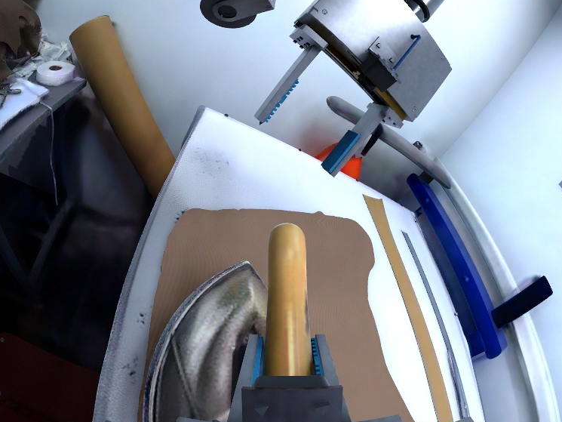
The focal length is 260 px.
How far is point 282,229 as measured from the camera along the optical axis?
0.21m

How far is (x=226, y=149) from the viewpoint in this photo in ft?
1.74

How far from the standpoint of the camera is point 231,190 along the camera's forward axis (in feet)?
1.48

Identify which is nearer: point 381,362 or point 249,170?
point 381,362

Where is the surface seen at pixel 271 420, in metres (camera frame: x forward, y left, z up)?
(0.055, 0.003, -0.057)

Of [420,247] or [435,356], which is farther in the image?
[420,247]

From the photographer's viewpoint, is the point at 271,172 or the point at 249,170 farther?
the point at 271,172

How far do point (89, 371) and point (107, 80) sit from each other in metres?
0.75

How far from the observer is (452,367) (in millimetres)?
414

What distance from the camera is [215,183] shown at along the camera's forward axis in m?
0.44

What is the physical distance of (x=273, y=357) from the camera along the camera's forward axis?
13.0cm

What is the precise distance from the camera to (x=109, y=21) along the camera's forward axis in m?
0.48

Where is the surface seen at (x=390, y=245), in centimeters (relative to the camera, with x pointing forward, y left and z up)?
(61.7, -27.5, -8.8)

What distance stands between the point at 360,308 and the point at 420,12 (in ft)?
1.39

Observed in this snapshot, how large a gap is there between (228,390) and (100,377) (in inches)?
5.47

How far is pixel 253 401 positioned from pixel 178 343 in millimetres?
150

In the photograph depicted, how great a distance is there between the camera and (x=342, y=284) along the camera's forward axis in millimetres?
423
